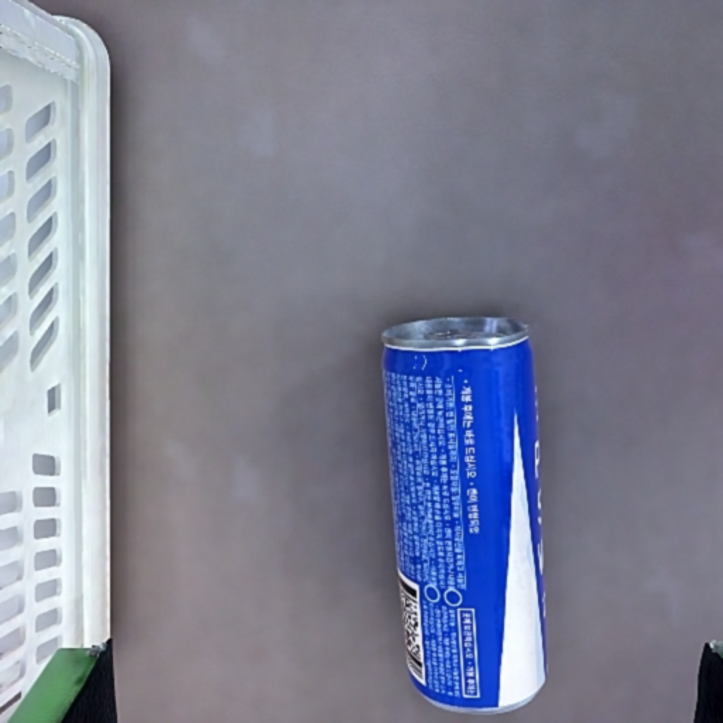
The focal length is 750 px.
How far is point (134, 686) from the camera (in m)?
0.32
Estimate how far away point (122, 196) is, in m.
0.28
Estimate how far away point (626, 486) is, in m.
0.30
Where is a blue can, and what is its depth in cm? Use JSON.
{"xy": [469, 517], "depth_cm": 24.4}
